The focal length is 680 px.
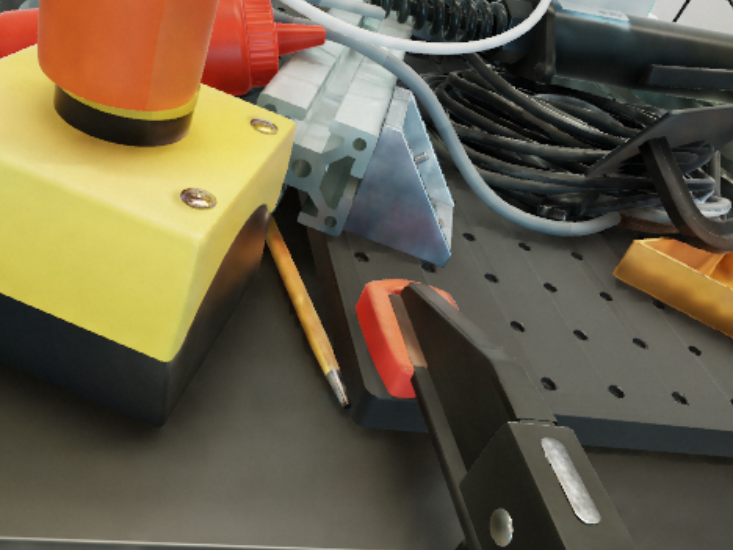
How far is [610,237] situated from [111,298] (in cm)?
23.9

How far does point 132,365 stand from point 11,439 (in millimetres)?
31

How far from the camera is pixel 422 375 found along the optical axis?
0.177m

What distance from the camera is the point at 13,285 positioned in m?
0.143

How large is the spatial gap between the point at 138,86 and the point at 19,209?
35 mm

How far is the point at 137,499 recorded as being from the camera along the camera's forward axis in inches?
5.79

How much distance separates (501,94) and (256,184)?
17.9cm

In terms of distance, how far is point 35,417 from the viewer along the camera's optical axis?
0.153 meters

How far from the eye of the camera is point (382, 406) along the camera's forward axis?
0.183 meters

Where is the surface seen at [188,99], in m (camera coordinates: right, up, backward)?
(-0.040, 0.040, -0.150)

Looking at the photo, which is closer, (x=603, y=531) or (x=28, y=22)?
(x=603, y=531)

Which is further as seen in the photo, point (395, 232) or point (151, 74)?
point (395, 232)

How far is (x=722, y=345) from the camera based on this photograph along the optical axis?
26.9 centimetres

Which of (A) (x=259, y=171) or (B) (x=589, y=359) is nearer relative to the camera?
(A) (x=259, y=171)

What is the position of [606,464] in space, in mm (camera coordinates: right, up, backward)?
(72, -57, -212)

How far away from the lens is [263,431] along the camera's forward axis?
0.174 m

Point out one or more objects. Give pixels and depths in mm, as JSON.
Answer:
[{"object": "yellow emergency stop box", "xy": [0, 173], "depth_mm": 132}, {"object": "pencil", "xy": [278, 245], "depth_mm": 231}, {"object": "orange wedge", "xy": [671, 273], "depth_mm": 270}]

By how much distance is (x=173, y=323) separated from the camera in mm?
141
